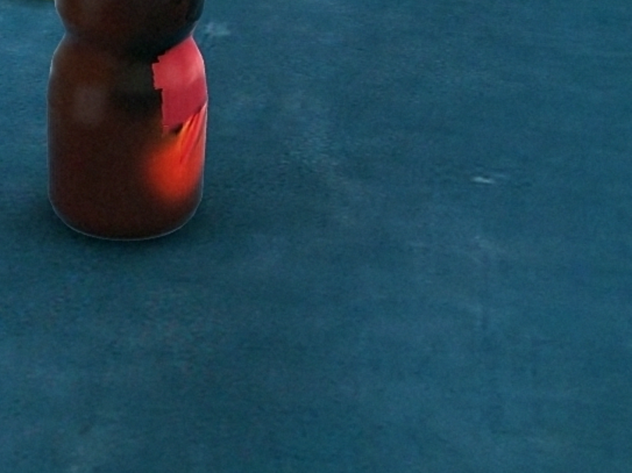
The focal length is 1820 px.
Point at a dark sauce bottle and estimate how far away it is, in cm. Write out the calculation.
Position in the image: (115, 22)
Opposite edges: (48, 75), (204, 76)
Span in pixels = √((204 - 48)² + (76 - 75)²) = 156 px
True span ≈ 5.2 cm
Depth = focal length × true span / span in pixels = 1820 × 5.2 / 156 = 60.7 cm
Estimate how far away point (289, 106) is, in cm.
72.5
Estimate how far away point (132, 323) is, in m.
0.569
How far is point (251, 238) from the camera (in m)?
0.622
